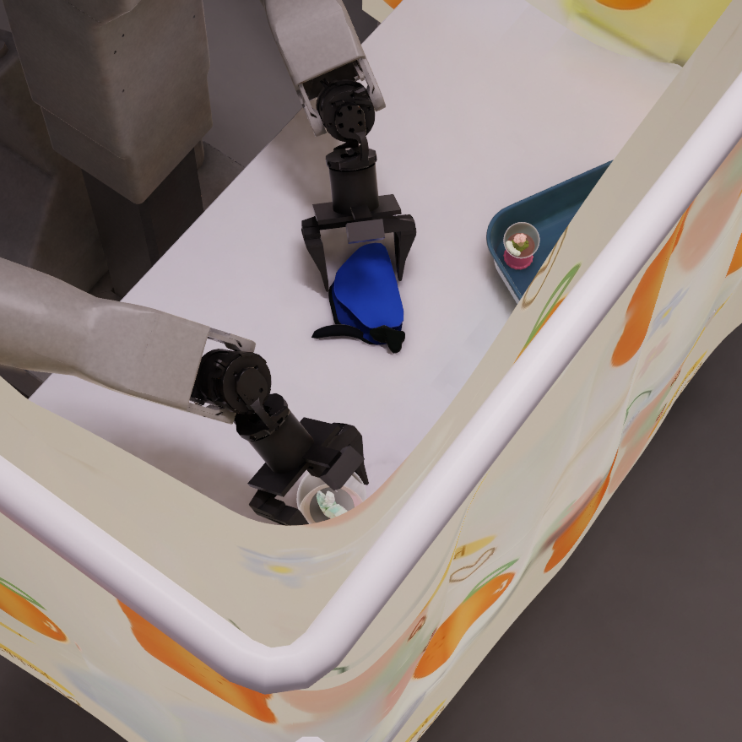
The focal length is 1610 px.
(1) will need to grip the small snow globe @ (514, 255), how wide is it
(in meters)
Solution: Around 0.04 metres
